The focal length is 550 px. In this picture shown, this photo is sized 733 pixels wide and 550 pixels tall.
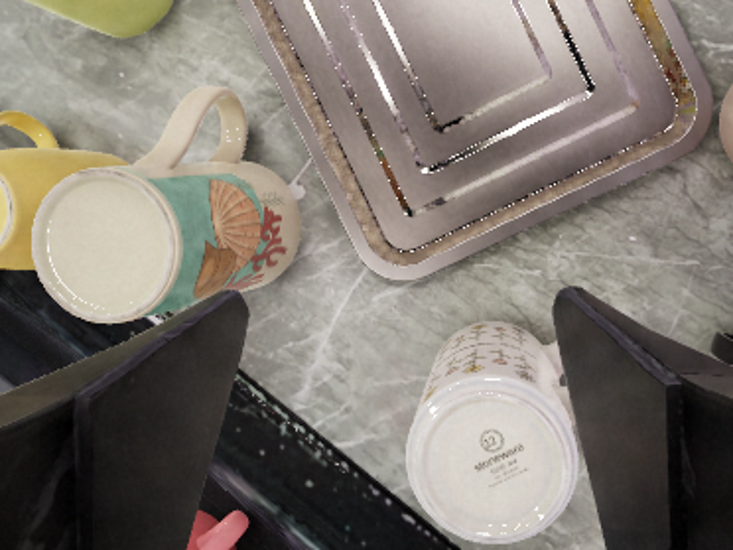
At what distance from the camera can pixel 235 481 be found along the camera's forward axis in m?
0.450

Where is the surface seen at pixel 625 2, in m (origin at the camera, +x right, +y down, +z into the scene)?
(0.174, -0.182, 0.325)

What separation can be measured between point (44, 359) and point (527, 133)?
0.396 metres

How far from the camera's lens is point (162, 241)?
10.97 inches

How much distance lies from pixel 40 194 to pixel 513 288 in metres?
0.295

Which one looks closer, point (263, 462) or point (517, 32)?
point (517, 32)

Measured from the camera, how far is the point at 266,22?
378 millimetres

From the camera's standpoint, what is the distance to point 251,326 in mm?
429

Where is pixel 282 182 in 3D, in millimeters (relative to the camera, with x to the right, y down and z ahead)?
(-55, -69, 399)

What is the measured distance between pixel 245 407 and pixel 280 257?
0.124 metres

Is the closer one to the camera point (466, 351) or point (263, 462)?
point (466, 351)

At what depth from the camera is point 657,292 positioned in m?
0.353

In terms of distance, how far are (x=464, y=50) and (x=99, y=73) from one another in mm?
269

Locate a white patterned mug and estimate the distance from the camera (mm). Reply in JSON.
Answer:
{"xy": [503, 403], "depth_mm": 272}

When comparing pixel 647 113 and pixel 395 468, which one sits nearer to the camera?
pixel 647 113

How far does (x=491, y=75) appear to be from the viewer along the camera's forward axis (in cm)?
35.3

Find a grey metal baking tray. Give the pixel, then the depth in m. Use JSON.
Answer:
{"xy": [554, 40], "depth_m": 0.340}

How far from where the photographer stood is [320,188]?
39.9cm

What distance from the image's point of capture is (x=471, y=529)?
285 millimetres
